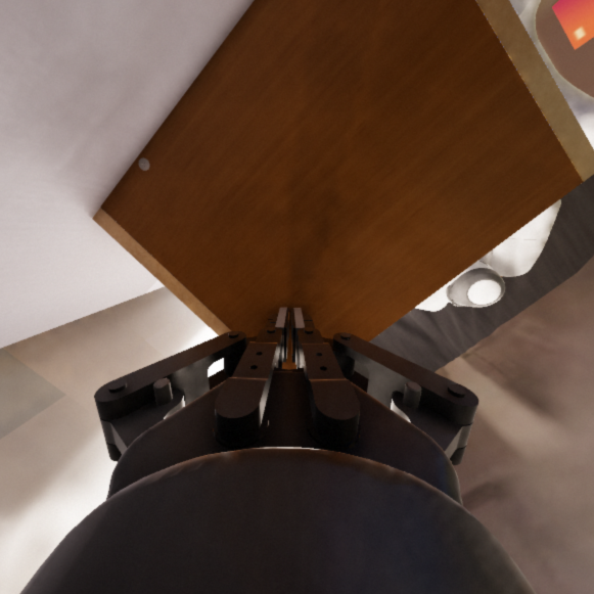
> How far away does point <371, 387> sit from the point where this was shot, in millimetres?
96 mm
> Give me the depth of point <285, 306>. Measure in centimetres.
16.5 cm
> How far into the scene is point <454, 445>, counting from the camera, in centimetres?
7.1 cm
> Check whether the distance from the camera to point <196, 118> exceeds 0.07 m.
yes
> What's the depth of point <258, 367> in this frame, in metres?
0.077 m
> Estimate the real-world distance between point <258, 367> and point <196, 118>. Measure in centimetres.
15.3 cm
